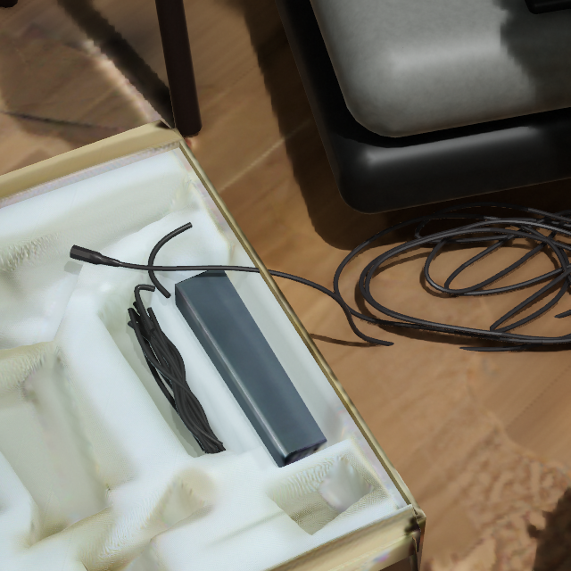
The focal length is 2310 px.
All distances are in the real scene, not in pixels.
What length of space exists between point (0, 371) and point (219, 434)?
0.160m

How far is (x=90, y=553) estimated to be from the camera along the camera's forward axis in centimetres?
153.2

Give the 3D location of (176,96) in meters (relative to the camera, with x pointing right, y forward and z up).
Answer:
(-0.087, 1.834, 0.150)

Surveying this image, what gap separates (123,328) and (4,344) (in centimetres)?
8.7

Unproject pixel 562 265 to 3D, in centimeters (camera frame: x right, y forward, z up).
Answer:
(21.2, 177.0, 1.5)

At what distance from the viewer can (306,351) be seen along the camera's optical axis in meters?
1.622

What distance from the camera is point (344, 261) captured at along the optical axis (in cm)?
177.8

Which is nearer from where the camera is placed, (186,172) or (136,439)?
(136,439)

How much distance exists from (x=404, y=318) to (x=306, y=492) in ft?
0.665

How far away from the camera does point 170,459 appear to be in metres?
1.565

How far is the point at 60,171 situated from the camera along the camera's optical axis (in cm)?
170.7

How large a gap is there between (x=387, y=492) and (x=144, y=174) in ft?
1.076

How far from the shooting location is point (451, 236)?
177.6 cm

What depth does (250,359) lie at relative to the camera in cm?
162.5

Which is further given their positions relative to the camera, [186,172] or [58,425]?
[186,172]

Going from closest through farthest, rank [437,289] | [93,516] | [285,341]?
[93,516] < [285,341] < [437,289]

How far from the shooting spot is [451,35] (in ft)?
5.427
